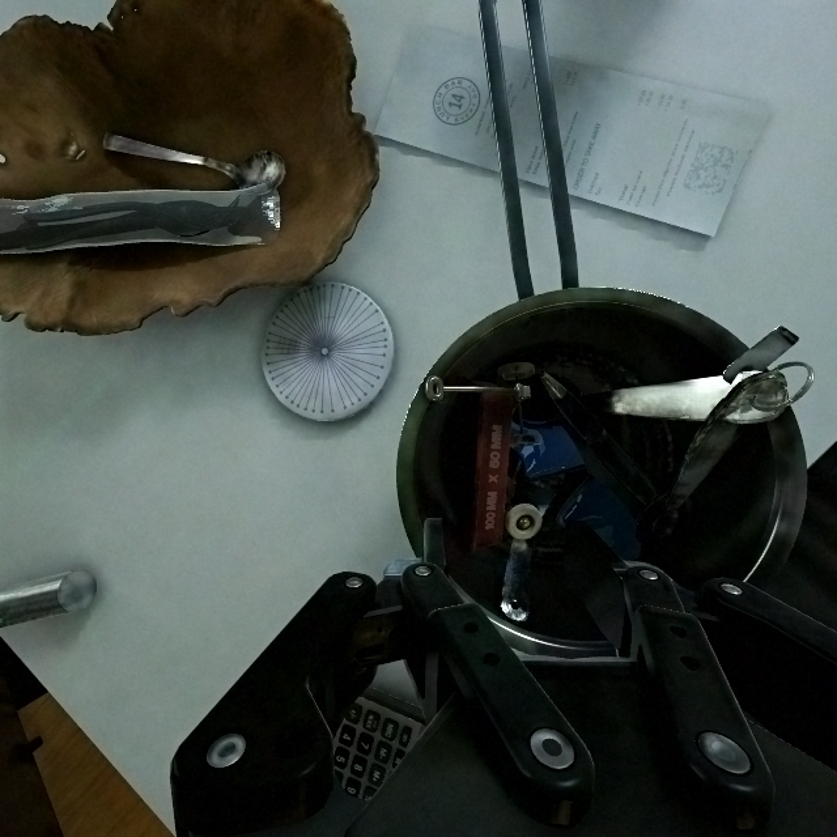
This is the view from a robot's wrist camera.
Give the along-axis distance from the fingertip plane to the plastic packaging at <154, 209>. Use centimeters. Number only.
15.5
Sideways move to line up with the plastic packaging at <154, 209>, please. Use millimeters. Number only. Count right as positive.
-217
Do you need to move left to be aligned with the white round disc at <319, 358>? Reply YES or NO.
YES.
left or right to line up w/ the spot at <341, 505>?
left
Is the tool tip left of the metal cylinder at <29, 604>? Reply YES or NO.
NO.
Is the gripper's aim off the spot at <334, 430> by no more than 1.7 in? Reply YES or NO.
NO.
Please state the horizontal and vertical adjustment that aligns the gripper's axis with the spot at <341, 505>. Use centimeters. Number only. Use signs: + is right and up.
(-9.3, -4.6)
